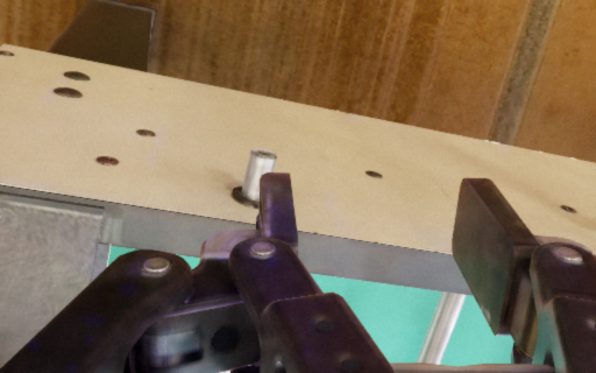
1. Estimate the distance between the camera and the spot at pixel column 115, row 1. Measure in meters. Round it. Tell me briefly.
1.07 m.
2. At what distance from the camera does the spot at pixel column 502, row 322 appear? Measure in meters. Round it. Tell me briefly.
About 0.14 m.
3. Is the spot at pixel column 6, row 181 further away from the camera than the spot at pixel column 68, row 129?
No
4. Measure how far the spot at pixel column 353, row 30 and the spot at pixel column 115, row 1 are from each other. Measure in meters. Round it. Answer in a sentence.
I'd say 0.41 m.
